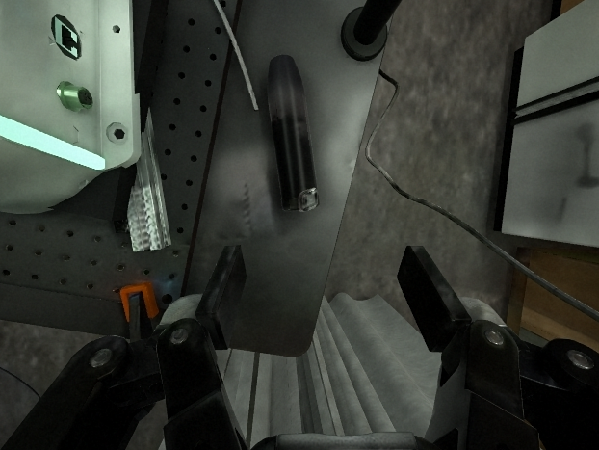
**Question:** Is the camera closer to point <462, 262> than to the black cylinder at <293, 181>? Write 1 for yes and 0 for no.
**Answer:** 0

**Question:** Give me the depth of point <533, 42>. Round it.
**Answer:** about 0.98 m

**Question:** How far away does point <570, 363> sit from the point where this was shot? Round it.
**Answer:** about 0.06 m

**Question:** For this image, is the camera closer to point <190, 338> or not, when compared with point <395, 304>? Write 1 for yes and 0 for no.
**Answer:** 1

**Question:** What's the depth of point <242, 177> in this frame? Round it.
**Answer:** about 0.26 m

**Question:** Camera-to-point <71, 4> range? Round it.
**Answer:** about 0.16 m

